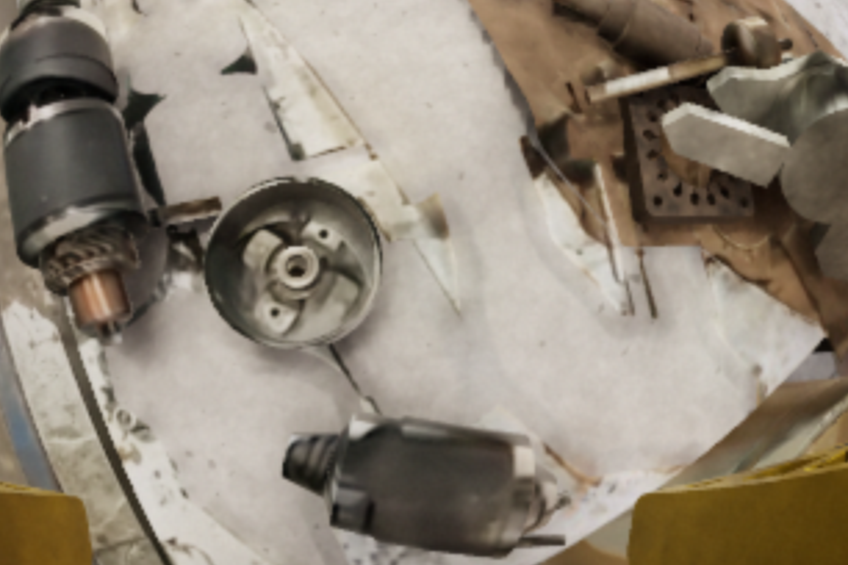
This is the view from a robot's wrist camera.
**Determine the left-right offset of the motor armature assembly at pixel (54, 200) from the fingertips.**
left 115 millimeters

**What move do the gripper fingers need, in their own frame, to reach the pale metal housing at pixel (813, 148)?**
right 199 millimeters / up 95 millimeters / forward 72 millimeters

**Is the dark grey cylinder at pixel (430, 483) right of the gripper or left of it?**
right

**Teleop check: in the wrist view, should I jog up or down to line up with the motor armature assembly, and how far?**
up 74 millimeters

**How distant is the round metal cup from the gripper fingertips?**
154 millimeters

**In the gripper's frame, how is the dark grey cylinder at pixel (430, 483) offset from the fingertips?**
right 24 millimeters / down 21 millimeters / forward 84 millimeters

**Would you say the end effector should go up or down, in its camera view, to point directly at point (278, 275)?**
up

